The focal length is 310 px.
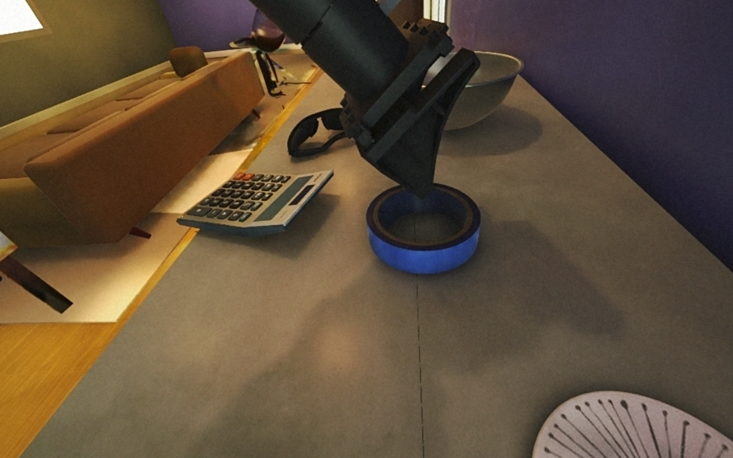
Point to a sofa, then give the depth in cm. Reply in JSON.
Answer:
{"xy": [141, 146], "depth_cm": 160.3}

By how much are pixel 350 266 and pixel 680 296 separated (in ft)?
0.76

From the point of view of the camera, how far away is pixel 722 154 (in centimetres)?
24.0

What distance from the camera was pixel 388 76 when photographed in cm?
21.3

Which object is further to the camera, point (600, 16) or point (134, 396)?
point (600, 16)

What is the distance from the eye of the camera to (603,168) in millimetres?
331

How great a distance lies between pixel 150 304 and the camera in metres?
0.25

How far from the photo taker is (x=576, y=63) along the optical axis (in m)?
0.43

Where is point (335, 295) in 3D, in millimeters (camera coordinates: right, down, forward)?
(-24, 51, 238)

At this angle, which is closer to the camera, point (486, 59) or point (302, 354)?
point (302, 354)

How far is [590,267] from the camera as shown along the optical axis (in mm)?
230

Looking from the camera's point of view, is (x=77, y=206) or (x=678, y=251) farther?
(x=77, y=206)

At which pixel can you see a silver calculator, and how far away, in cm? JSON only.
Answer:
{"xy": [250, 210], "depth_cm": 31.1}

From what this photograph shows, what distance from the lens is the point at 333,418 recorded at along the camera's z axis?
0.563ft

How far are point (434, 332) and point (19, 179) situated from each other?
194.4cm

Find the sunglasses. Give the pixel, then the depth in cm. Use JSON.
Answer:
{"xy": [305, 129], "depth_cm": 45.6}

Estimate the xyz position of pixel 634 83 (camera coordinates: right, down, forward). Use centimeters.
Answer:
(29.2, -15.7, 32.9)

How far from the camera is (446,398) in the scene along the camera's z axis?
172 millimetres

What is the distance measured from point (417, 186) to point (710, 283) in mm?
218

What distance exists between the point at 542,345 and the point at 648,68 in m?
0.32
